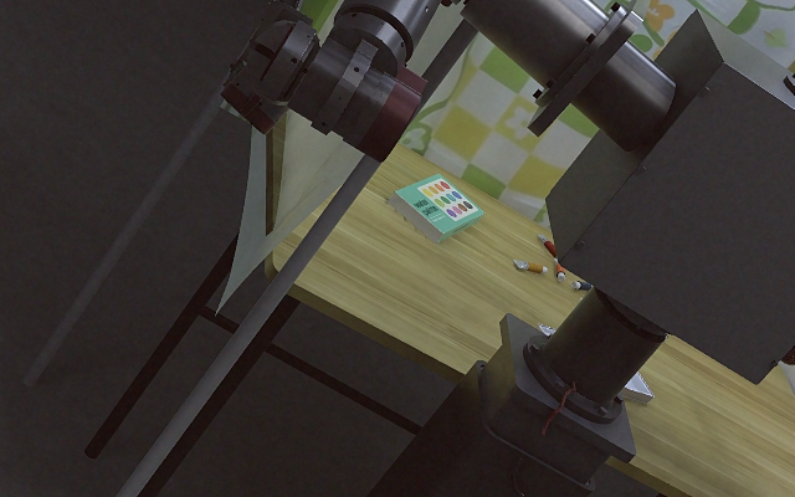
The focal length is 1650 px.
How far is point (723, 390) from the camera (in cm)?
254.9
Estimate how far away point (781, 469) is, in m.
2.44
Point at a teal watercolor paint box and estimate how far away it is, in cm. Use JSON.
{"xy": [435, 198], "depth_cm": 239.9}
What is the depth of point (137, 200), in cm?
355.6
